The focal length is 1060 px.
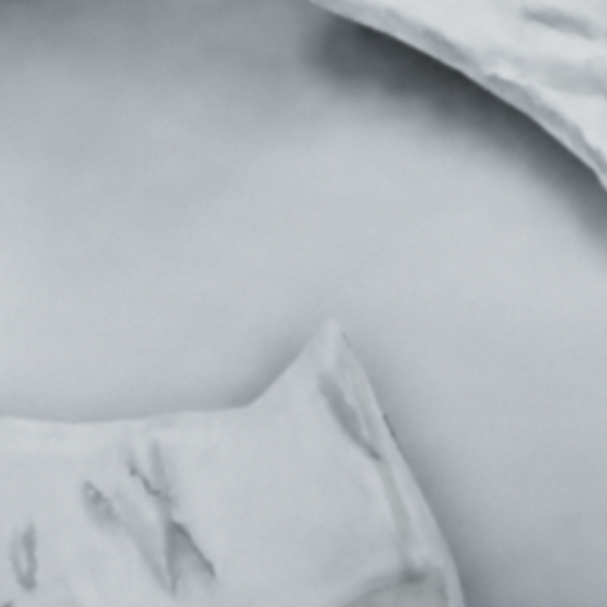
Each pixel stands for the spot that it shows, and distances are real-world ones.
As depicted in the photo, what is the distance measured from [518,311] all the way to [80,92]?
0.058m

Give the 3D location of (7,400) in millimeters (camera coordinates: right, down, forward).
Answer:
(-33, 11, 117)

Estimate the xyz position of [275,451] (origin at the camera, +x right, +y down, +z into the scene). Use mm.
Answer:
(-3, 15, 109)

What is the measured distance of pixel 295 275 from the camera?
124mm

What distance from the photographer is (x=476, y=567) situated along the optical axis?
4.69 inches

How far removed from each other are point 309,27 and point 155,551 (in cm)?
6.6

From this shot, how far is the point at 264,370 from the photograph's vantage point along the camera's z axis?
0.397 feet

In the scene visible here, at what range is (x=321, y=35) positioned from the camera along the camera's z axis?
13.1 centimetres

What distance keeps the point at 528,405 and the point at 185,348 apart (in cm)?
3.9

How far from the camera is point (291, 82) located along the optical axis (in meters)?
0.129

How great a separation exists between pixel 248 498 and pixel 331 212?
3.6cm

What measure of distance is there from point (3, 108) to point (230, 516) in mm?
55

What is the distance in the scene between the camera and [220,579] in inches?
4.16

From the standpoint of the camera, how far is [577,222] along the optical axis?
12.9cm

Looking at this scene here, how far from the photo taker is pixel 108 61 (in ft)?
0.416

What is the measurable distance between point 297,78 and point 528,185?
0.031 m

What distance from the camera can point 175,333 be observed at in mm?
121

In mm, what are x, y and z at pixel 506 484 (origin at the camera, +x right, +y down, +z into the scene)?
(22, 19, 121)
